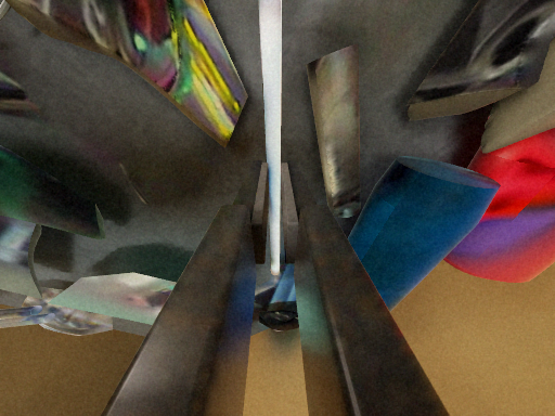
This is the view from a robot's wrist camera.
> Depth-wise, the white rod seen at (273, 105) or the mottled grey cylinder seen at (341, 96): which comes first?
white rod
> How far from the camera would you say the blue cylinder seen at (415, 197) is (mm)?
126
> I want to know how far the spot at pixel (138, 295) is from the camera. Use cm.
23.7
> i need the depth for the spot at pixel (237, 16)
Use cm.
11.9
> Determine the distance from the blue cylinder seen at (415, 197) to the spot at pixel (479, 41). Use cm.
10.1
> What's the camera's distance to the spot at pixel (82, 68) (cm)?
13.6
